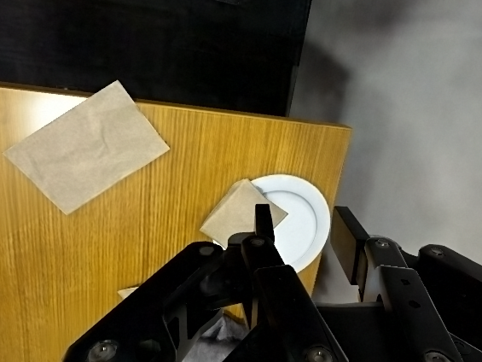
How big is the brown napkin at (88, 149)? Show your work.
Physical size: about 16.1 cm
Edge pixels: (34, 184), (143, 114)
Size in the image = sqrt((143 - 34)^2 + (184 - 114)^2) = 130 px
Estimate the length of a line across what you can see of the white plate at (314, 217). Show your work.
Physical size: about 8.8 cm
Edge pixels: (277, 225), (328, 206)
Size in the image = sqrt((328 - 277)^2 + (225 - 206)^2) = 54 px
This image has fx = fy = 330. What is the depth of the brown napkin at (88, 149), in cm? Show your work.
Depth = focal length * physical size / size in the image = 330 * 16.1 / 130 = 40.9 cm
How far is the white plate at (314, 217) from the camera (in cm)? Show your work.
Depth = focal length * physical size / size in the image = 330 * 8.8 / 54 = 53.8 cm
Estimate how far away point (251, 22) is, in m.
1.13
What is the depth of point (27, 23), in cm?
98.7
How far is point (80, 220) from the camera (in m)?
0.44
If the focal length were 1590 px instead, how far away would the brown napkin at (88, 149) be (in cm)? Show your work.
Depth = focal length * physical size / size in the image = 1590 * 16.1 / 130 = 196.9 cm
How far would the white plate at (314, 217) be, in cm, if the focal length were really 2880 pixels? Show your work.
Depth = focal length * physical size / size in the image = 2880 * 8.8 / 54 = 469.3 cm
